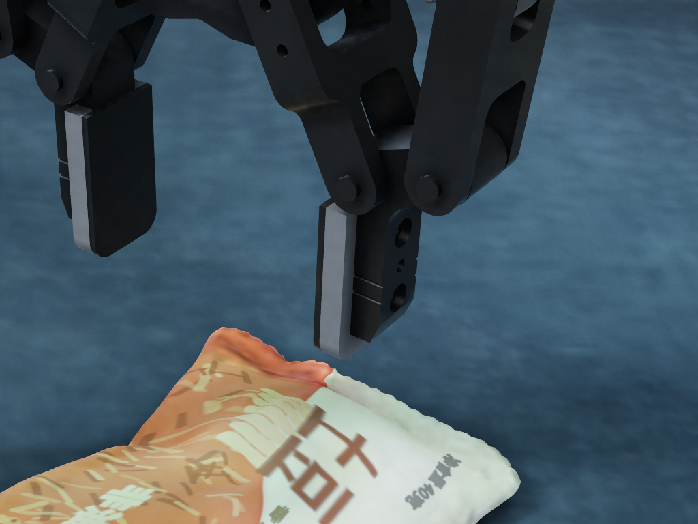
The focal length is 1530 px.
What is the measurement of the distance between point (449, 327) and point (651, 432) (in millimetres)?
75

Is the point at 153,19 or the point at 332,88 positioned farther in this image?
the point at 153,19

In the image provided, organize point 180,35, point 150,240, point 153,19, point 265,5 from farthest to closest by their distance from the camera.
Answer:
point 180,35
point 150,240
point 153,19
point 265,5

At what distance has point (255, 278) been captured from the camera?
50.3 cm

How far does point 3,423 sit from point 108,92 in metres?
0.132

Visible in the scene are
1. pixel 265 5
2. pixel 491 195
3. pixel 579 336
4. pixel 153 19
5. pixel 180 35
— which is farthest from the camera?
pixel 180 35

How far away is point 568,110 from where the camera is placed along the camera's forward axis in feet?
2.034

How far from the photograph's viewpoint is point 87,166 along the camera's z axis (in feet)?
1.122

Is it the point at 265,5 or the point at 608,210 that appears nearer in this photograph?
the point at 265,5

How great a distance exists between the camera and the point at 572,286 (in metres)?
0.508

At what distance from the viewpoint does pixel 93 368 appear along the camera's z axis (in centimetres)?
45.7

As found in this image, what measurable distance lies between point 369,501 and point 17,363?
0.442ft

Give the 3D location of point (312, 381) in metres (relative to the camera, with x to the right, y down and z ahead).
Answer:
(-0.010, 0.033, 0.425)

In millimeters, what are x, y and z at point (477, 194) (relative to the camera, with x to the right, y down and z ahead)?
(47, -25, 558)

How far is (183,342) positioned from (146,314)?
1.9 cm

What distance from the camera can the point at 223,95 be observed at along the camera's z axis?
24.32 inches

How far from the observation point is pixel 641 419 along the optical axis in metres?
0.448

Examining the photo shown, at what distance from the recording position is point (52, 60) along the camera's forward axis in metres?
0.332

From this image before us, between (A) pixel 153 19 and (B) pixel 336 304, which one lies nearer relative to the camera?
(B) pixel 336 304

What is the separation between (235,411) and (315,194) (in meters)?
0.163

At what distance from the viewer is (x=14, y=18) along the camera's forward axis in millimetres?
335

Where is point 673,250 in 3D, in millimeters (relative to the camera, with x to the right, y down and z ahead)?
(112, -4, 530)

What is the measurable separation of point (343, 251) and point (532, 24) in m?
0.061
